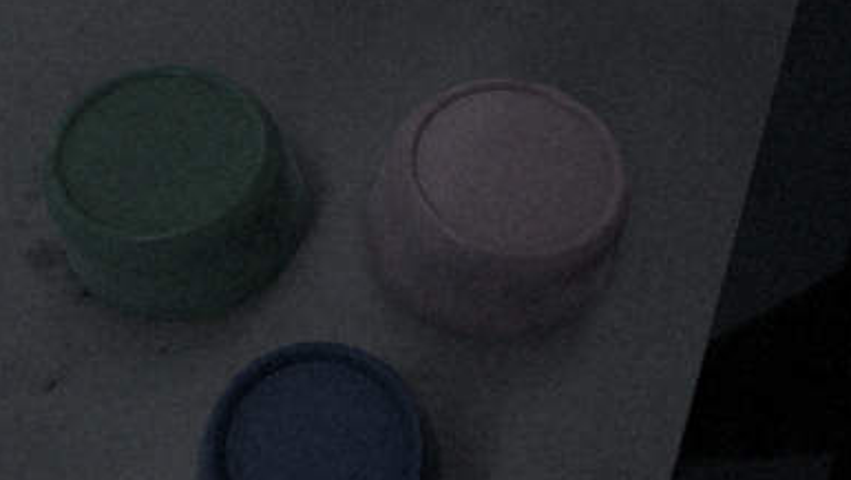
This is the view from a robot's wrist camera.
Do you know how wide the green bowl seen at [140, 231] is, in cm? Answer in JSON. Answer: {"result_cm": 9.8}
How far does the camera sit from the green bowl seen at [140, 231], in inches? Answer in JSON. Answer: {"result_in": 8.4}
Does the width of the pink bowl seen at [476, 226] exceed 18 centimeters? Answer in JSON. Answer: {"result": false}
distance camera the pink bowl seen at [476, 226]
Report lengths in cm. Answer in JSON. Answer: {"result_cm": 21.6}
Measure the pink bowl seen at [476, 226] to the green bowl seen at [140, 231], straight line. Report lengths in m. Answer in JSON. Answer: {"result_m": 0.127}
